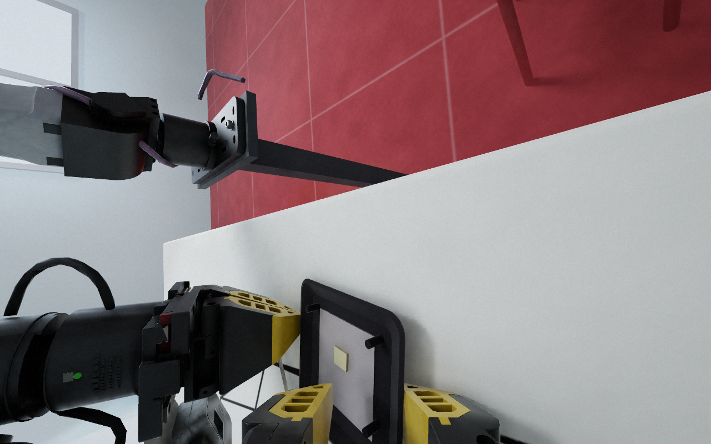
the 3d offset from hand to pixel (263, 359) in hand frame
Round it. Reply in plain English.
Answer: Looks like 3 inches to the left, 0 inches up and 1 inch forward.
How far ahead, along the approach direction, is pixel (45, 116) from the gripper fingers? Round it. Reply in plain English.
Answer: Approx. 3 inches.
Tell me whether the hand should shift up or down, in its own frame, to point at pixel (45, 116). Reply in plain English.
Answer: In the end effector's frame, pointing straight at pixel (45, 116) requires the gripper to move up.
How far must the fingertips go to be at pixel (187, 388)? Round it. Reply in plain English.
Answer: That's about 5 inches.
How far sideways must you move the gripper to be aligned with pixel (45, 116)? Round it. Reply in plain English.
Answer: 11 inches to the left.
